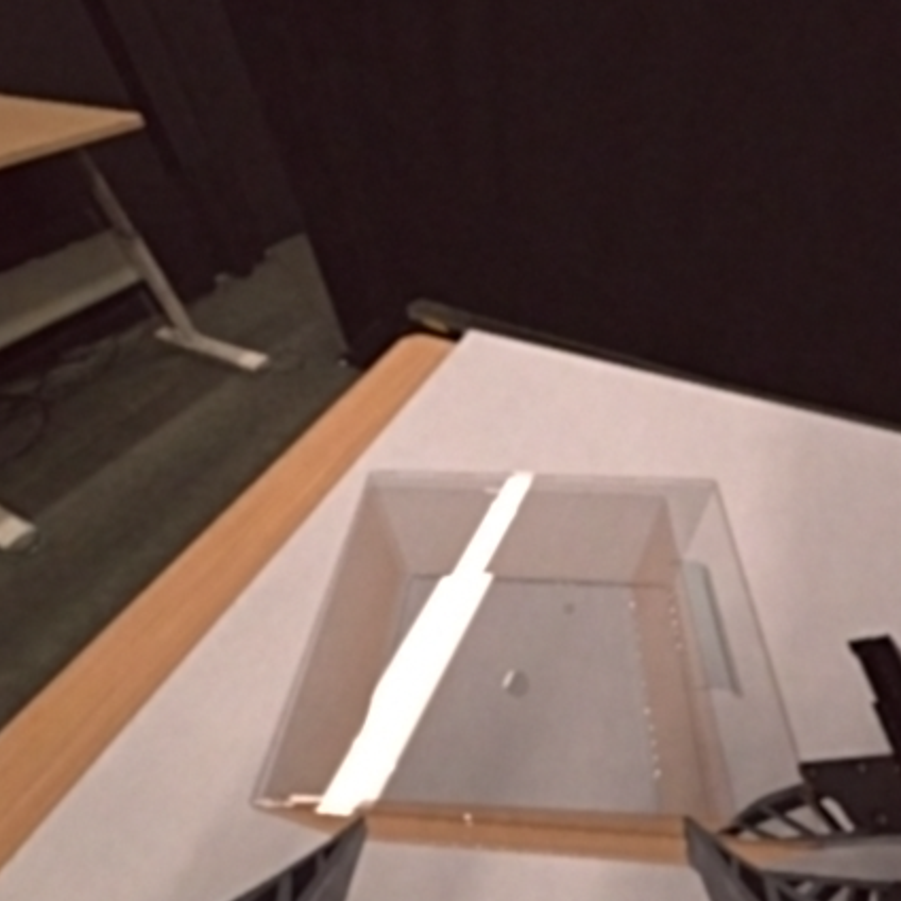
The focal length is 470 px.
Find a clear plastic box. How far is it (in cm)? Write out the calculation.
Pixel: (596, 638)
Endpoints: (300, 661), (775, 674)
Apparent size = √((775 − 300)² + (674 − 661)²) = 475 px
Actual size ≈ 19.1 cm
Depth = focal length × actual size ÷ apparent size = 470 × 19.1 ÷ 475 = 18.9 cm
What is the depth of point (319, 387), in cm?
156.4
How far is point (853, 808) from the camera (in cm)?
16.8
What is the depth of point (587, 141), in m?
1.210
